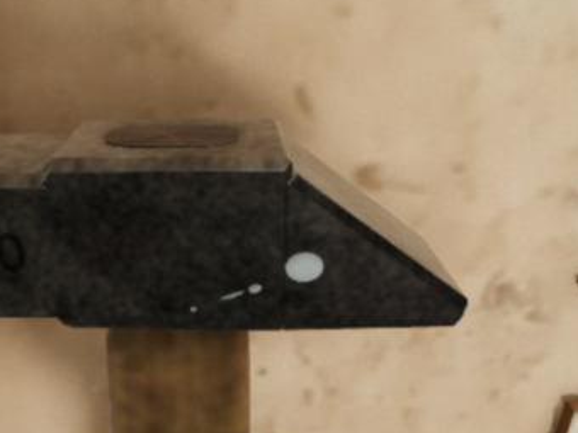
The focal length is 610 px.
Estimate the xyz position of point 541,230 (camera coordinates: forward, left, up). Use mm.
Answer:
(148, -57, -3)

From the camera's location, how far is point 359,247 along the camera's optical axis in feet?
0.257

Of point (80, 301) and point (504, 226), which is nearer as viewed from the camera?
point (80, 301)

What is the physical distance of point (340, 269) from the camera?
7.9 cm

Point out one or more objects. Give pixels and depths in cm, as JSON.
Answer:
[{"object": "wooden handled hammer", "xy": [162, 211], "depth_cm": 7.4}]

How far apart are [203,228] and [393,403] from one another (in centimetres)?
10.5

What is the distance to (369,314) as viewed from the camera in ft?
0.271

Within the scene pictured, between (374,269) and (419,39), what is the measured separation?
0.067 m

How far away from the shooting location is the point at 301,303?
0.264 ft

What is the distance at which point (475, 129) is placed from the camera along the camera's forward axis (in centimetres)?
13.7

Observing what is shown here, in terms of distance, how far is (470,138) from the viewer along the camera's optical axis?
138 mm

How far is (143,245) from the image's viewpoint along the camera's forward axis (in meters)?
0.075

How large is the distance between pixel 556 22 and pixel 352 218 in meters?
0.081

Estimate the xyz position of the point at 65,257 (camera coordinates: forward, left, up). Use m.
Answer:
(0.075, 0.028, -0.005)

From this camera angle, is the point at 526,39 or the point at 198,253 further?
the point at 526,39

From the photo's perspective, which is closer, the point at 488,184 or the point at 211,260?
the point at 211,260

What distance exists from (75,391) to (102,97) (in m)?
0.075

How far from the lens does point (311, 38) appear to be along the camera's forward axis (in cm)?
12.7
